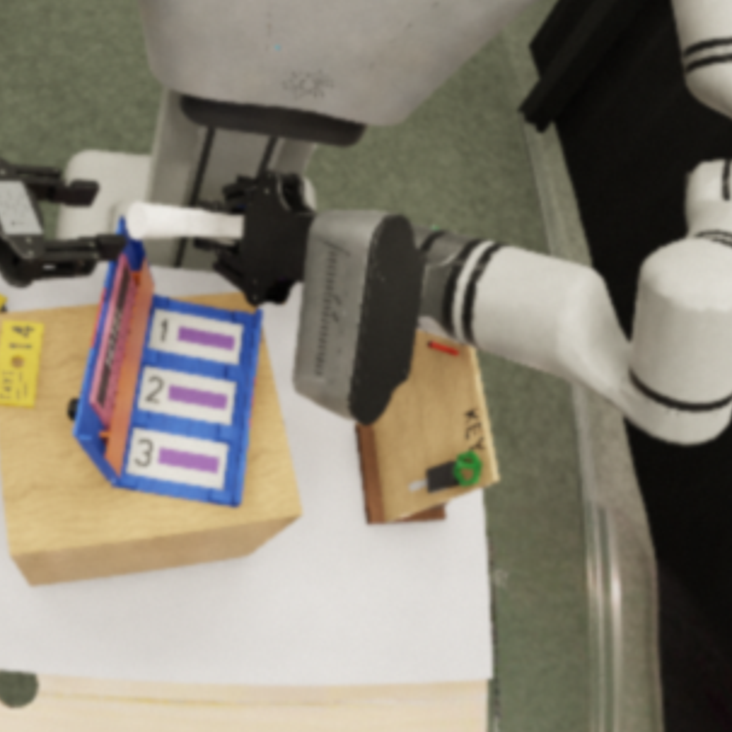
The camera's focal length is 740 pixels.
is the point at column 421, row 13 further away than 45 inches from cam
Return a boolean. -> false
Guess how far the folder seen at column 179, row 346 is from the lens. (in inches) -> 24.4 inches
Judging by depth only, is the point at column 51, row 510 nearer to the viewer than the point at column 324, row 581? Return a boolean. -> true
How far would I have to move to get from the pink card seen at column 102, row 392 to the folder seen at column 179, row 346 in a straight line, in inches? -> 5.4 inches
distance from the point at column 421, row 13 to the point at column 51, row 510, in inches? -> 18.4 inches
